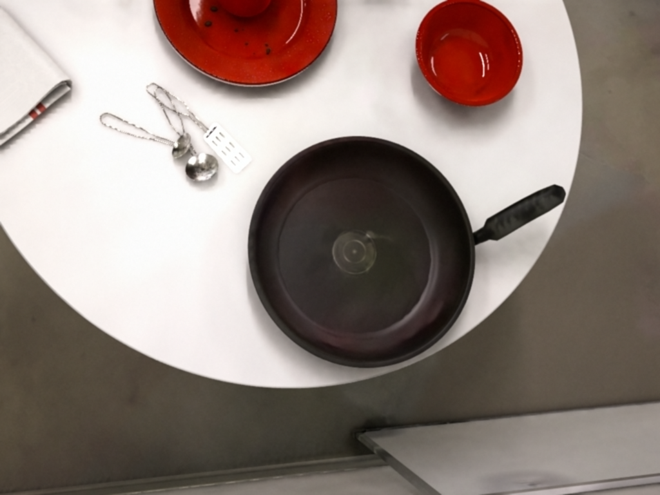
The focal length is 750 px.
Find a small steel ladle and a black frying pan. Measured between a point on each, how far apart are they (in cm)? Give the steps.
Small steel ladle: at (178, 149), depth ≈ 102.8 cm
Black frying pan: at (376, 235), depth ≈ 106.6 cm
Difference across the image ≈ 29.9 cm
Depth difference = 106.6 - 102.8 = 3.8 cm
Total distance = sqrt(difference across the image^2 + depth difference^2) = sqrt(29.9^2 + 3.8^2) = 30.1 cm
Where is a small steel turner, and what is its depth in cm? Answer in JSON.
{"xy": [213, 129], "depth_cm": 104.2}
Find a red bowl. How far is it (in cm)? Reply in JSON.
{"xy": [460, 46], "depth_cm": 113.9}
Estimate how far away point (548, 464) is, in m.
1.38
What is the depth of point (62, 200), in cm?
99.1
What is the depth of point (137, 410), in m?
1.67
